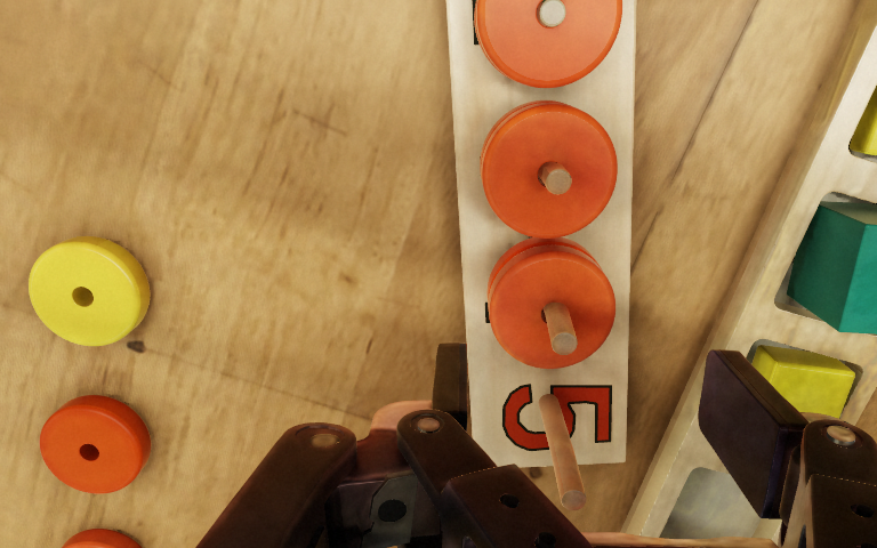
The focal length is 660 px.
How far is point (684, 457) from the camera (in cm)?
22.8
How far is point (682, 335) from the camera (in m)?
0.229
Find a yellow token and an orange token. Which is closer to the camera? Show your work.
Yellow token: pixel (107, 321), depth ≈ 22.0 cm
Orange token: pixel (516, 282), depth ≈ 18.9 cm
Comparison: 18.9 < 22.0
Closer to the camera: orange token
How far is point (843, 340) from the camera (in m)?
0.213
